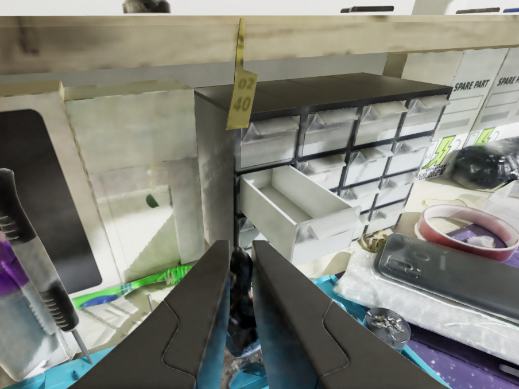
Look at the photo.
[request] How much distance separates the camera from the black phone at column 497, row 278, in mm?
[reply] 243 mm
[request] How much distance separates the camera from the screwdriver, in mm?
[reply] 151 mm
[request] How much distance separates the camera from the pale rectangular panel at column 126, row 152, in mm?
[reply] 204 mm
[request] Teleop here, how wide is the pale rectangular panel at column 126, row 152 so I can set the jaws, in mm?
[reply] 84 mm
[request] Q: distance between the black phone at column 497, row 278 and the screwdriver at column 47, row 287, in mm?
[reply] 340 mm
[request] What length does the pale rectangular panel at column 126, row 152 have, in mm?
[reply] 163 mm
